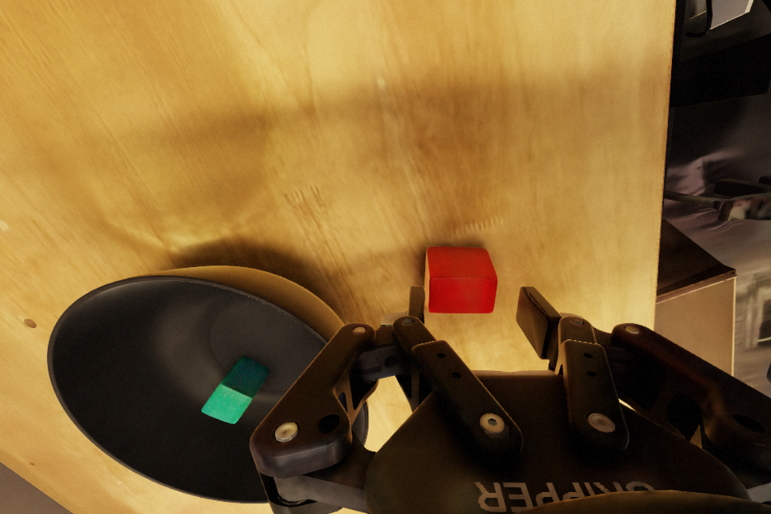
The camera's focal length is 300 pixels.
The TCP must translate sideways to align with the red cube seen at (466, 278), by 0.1 cm to the left.
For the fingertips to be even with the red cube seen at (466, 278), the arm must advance 0.8 cm.
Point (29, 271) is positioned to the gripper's left.
